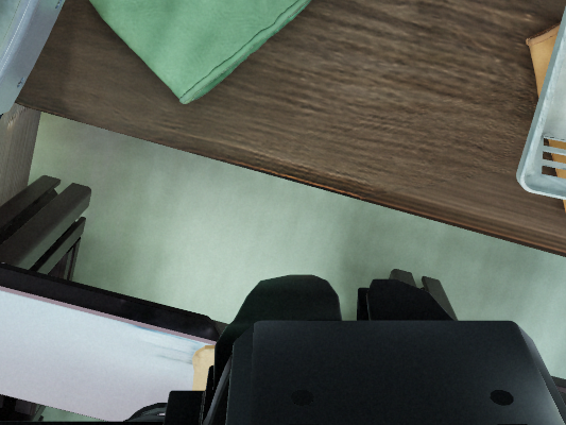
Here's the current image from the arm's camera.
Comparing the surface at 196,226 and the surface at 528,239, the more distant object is the surface at 196,226.
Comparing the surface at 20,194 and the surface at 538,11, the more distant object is the surface at 20,194.
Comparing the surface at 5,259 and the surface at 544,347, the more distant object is the surface at 544,347.
